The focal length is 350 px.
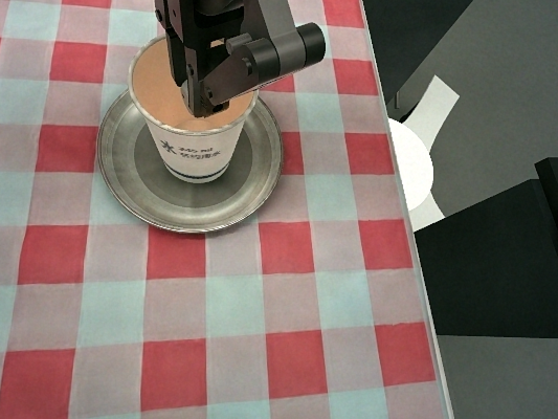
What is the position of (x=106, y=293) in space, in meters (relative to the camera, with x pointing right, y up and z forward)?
(-0.116, -0.057, 0.225)

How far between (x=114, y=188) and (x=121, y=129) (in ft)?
0.172

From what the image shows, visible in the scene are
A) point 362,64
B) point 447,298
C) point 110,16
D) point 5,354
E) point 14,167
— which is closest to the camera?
point 5,354

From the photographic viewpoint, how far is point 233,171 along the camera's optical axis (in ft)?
0.892

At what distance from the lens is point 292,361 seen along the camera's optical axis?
0.775ft

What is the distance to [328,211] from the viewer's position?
279mm

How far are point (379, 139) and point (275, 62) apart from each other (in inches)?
9.11

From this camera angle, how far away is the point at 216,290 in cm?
24.1

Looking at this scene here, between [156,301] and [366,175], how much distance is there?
0.637 ft

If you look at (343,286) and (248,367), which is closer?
(248,367)

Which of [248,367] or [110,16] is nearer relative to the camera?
[248,367]

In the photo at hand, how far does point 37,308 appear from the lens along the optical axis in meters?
0.213

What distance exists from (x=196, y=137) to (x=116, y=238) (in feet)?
0.345

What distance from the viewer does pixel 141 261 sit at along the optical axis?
0.236 meters

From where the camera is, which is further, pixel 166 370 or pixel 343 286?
pixel 343 286

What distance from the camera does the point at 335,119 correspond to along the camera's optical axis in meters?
0.310

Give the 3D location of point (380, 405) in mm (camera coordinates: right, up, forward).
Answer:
(69, -133, 240)

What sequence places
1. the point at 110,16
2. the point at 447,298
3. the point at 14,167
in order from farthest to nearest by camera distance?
the point at 447,298
the point at 110,16
the point at 14,167

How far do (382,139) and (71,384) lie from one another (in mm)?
298

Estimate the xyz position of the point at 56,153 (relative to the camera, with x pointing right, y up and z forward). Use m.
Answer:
(-0.166, 0.042, 0.248)

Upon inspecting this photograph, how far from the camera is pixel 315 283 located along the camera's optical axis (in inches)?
10.14

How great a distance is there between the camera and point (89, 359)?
0.691 ft

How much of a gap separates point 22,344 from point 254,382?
0.487 ft
